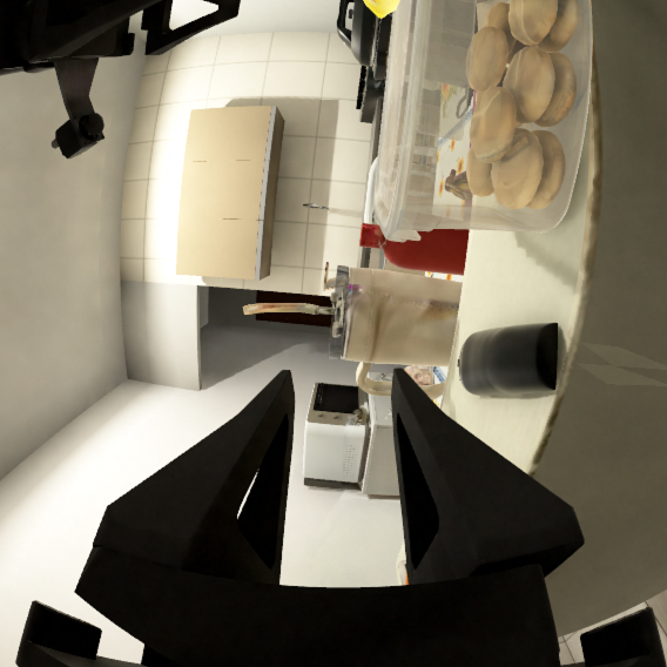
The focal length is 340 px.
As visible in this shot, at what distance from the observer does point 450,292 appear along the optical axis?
34.0cm

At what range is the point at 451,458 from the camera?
0.194 feet

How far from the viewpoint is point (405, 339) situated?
335 millimetres

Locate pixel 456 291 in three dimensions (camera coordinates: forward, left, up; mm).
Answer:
(342, -129, 44)

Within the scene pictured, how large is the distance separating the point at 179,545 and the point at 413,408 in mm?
60

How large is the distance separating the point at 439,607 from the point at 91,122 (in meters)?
0.279

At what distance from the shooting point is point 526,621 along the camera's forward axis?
1.08 inches

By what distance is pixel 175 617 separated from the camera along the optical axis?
0.032 meters

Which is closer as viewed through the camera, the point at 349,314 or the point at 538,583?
the point at 538,583

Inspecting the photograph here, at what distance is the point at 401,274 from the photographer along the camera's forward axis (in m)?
0.358

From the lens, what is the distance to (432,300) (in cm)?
33.3

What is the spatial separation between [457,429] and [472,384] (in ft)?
0.494

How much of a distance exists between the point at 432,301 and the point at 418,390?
10.16 inches

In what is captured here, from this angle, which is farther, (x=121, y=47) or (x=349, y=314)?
(x=349, y=314)

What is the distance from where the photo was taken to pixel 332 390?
1999 millimetres

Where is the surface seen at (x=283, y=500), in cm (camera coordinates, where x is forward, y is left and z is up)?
(9.5, 1.5, -5.1)

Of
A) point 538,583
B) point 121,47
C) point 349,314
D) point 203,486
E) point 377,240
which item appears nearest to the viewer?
point 538,583
